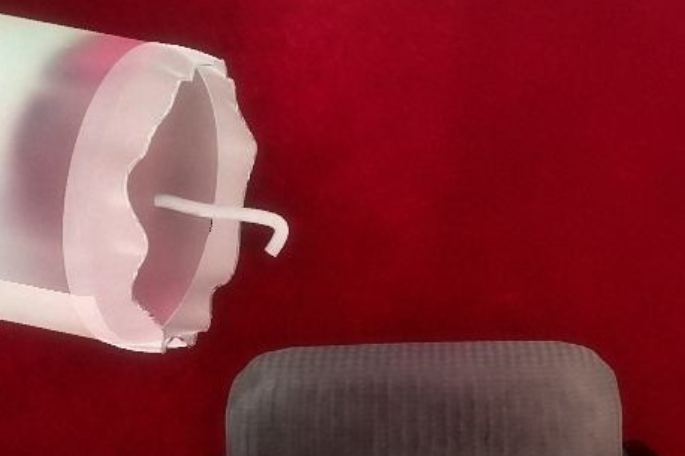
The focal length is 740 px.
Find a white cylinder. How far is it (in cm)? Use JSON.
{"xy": [112, 180], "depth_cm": 9.6}
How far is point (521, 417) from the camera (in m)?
0.095
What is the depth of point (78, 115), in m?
0.098
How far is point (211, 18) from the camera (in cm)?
14.6
